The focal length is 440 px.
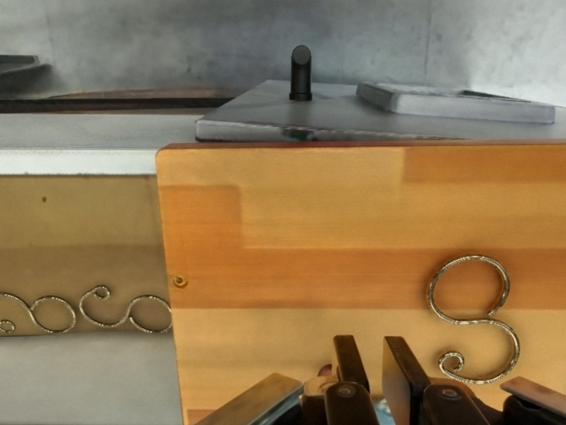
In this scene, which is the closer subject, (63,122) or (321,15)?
(63,122)

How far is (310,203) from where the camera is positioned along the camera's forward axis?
19.1cm

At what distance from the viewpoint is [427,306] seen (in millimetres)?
205

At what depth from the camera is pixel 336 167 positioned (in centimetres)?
18.5

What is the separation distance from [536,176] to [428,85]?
0.59 metres

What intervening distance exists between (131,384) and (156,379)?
1.6cm

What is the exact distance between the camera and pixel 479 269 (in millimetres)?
198

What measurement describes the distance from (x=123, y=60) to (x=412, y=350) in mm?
686

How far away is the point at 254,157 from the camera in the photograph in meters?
0.18

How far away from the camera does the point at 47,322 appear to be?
33.8 cm

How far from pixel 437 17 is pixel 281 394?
2.362ft

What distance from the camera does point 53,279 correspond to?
1.051ft

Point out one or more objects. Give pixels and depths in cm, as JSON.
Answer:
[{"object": "metal wire hook", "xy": [81, 308], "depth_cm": 33.1}]

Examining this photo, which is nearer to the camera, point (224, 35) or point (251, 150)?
point (251, 150)

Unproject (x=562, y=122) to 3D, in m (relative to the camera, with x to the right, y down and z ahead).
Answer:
(0.189, -0.061, 0.296)

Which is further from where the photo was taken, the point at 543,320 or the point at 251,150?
the point at 543,320

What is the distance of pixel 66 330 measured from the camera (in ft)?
1.11

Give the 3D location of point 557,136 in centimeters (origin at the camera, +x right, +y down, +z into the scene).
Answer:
(13.9, -3.9, 22.3)
